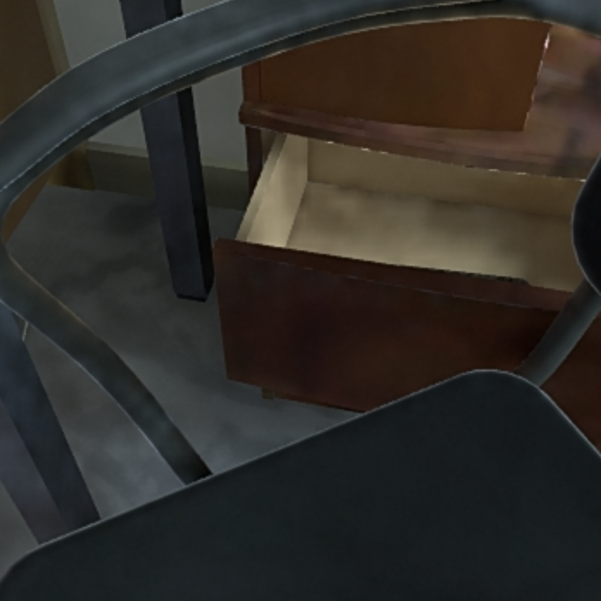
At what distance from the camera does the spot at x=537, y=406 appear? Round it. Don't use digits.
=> fifty-four centimetres
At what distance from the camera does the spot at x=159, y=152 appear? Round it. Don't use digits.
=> ninety-nine centimetres
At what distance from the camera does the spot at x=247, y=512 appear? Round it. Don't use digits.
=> forty-eight centimetres
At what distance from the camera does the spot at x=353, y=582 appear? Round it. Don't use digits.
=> forty-five centimetres
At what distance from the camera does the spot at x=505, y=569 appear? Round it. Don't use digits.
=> forty-six centimetres
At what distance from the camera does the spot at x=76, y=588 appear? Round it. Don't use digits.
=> forty-four centimetres
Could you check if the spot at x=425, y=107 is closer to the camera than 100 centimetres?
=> yes
